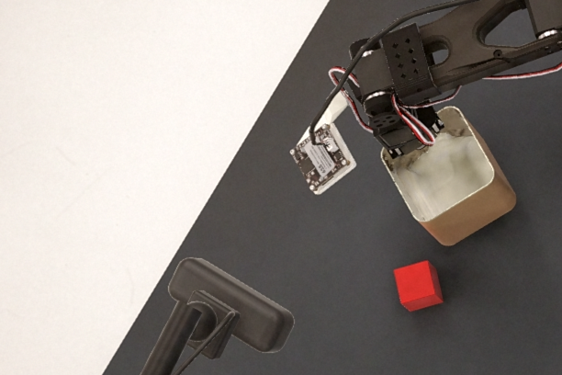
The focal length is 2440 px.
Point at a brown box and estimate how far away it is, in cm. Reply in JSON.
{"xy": [486, 210], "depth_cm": 197.8}
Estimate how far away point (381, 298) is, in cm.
204.5
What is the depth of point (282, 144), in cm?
210.5
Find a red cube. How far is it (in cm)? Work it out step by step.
Pixel: (416, 285)
Edges: (412, 264), (424, 306)
Size in pixels = √((424 - 412)² + (306 - 264)²) = 44 px
Physical size ≈ 3.8 cm
Distance from the camera = focal length × physical size / size in pixels = 2440 × 3.8 / 44 = 210.7 cm
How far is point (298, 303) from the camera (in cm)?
206.4
